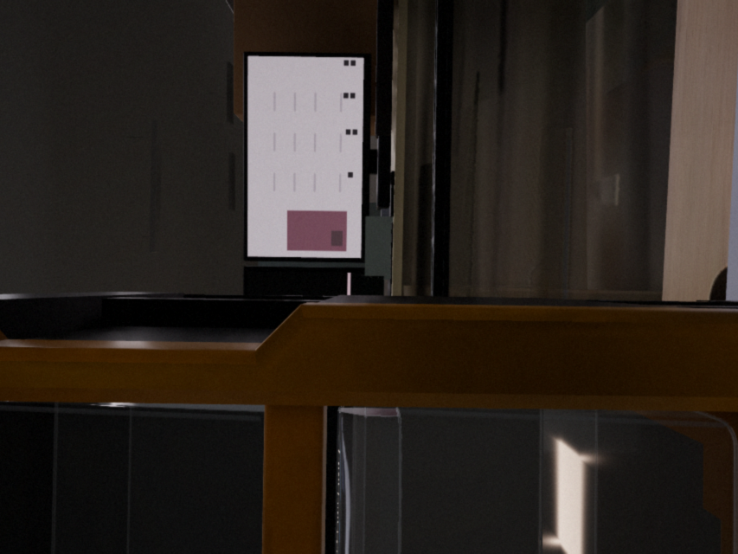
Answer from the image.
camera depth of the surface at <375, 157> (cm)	159.9
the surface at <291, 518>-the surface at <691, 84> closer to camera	surface at <291, 518>
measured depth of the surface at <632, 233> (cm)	164.0
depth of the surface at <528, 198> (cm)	146.3
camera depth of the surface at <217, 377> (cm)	9.7
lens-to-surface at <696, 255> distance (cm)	37.2
